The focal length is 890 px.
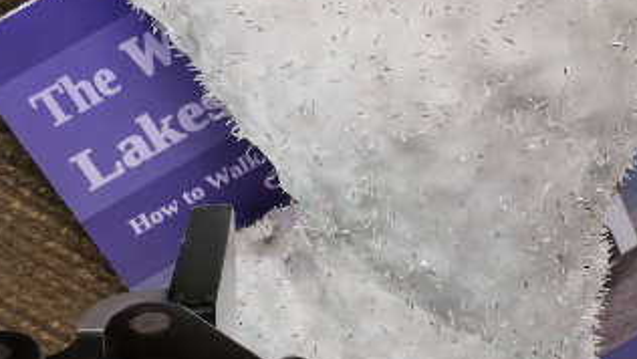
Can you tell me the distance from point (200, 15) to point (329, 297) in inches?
2.63

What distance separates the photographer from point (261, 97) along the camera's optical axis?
0.570 ft

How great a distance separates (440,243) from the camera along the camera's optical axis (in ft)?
0.570

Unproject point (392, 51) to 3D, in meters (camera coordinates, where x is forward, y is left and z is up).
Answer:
(0.161, -0.013, 0.023)

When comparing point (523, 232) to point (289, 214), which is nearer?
point (523, 232)

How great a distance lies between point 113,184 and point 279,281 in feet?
0.183

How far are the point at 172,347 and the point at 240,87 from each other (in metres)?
0.079

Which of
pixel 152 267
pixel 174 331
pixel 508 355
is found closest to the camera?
pixel 174 331

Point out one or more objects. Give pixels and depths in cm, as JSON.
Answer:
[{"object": "white plush toy", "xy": [466, 224], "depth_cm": 17.0}]

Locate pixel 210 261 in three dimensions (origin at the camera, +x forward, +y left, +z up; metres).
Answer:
(0.133, 0.016, -0.012)

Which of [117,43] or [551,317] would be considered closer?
[551,317]

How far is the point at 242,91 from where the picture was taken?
0.176 m

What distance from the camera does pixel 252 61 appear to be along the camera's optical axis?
0.560 ft

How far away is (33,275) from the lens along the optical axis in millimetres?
245

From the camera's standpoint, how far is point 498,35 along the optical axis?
6.23 inches

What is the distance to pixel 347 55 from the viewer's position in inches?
6.43

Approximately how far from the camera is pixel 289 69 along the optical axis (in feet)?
0.550

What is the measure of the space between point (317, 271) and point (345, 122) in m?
0.042
